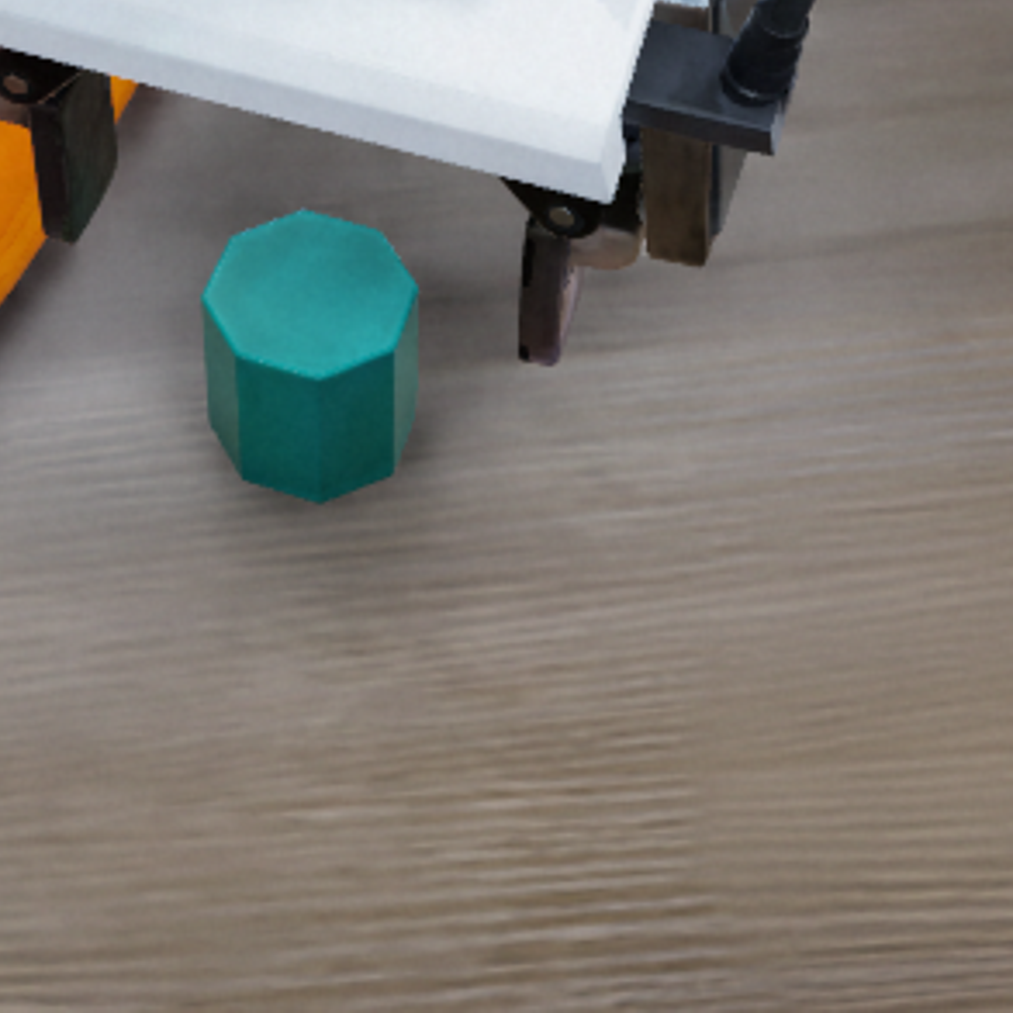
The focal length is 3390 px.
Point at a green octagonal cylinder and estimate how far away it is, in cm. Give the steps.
Location: (354, 399)
Edge pixels: (309, 210), (309, 500)
Apparent span = 500 - 210 = 290 px
Real span ≈ 5.5 cm
Depth = focal length · real span / apparent span = 3390 · 5.5 / 290 = 64.3 cm
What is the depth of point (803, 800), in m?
0.607
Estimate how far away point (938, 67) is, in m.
0.712
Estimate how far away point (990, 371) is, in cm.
66.4
